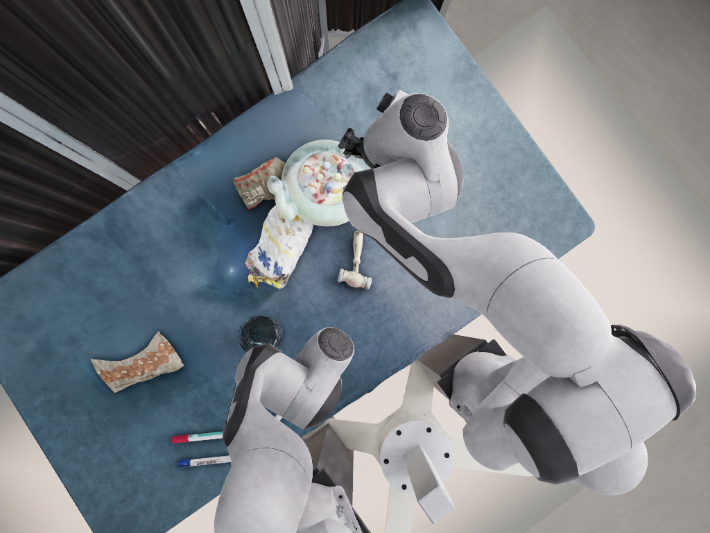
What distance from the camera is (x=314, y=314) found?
4.270ft

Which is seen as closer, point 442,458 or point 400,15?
point 400,15

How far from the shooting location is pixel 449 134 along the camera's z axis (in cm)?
134.2

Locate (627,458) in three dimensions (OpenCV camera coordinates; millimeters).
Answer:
(323, 227, 642)

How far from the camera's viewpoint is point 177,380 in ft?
4.224

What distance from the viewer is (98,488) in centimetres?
126.5

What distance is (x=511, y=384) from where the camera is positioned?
922mm

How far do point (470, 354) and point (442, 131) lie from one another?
669 mm

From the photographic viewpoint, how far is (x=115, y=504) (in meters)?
1.261

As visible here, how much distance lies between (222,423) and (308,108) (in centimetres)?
79.1

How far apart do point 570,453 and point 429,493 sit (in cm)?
73.8

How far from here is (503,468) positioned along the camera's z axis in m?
0.904

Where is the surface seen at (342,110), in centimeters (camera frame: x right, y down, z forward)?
(-3.0, -38.9, 134.9)

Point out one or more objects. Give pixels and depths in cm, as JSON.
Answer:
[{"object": "beige toy", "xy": [355, 277], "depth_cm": 127.7}]

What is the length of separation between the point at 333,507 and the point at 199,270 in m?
0.627

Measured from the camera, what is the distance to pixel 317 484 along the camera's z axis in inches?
49.06

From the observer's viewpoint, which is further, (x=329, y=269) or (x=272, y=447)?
(x=329, y=269)

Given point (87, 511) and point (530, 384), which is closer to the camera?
point (530, 384)
